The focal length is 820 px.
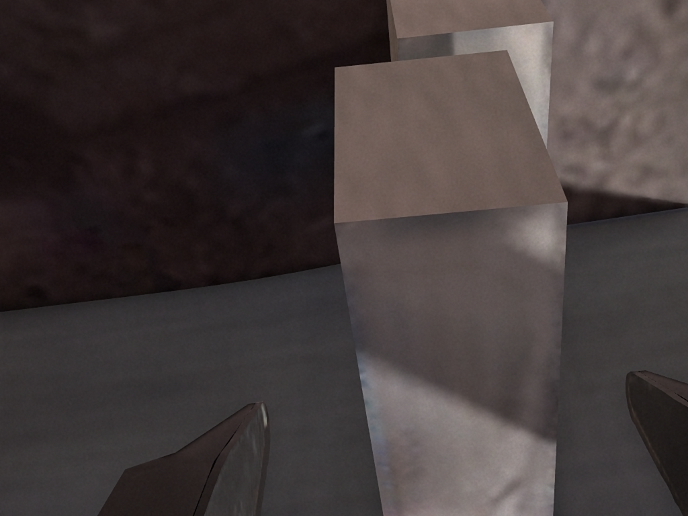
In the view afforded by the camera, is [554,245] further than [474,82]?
No

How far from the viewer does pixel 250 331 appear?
0.644 ft

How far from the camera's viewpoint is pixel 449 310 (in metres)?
0.098

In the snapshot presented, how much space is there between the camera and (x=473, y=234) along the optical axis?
9.1cm

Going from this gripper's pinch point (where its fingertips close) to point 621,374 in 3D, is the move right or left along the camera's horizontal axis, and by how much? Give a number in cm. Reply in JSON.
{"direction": "right", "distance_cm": 4.1}

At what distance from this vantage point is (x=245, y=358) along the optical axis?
18.9 cm

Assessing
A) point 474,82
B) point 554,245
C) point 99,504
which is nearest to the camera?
point 554,245

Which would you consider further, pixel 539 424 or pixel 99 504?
pixel 99 504

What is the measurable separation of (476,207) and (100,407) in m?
0.122

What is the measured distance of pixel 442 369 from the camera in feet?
0.340

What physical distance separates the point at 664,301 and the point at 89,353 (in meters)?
0.136

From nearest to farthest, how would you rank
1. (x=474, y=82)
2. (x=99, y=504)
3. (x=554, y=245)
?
(x=554, y=245) < (x=474, y=82) < (x=99, y=504)

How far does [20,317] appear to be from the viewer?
212mm

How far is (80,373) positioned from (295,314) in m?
0.053

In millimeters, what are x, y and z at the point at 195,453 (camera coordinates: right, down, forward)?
(-19, 25, 104)

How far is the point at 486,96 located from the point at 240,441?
57mm

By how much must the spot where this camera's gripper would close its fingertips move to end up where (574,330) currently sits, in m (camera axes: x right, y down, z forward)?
(0.035, -0.007, 0.048)

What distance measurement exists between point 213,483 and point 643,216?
155 millimetres

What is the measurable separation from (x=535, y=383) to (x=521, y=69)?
5.2cm

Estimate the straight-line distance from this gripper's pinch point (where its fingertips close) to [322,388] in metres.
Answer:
0.049

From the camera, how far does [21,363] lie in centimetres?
19.7

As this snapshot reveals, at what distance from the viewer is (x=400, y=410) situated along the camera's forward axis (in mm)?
108

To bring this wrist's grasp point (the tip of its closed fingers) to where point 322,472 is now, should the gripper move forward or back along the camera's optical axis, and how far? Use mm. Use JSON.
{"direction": "forward", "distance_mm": 26}

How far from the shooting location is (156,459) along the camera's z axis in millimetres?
103

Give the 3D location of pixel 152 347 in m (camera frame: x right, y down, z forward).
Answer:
(-0.046, 0.021, 0.196)

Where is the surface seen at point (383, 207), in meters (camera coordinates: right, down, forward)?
(0.004, -0.006, 0.091)

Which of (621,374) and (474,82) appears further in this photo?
(621,374)
